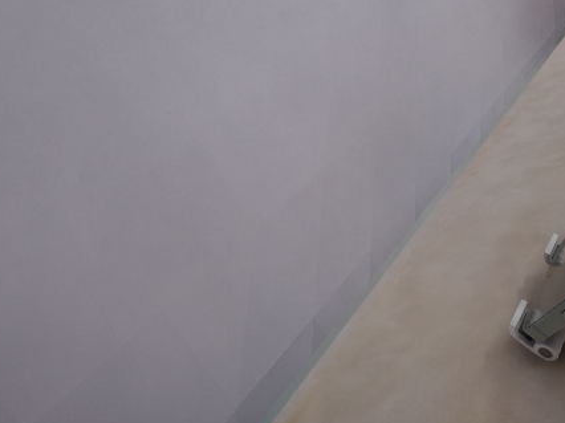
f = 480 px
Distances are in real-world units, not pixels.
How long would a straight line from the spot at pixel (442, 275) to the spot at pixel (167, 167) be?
181 mm
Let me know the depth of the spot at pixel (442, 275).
297 mm
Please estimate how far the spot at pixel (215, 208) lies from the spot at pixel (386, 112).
193 mm
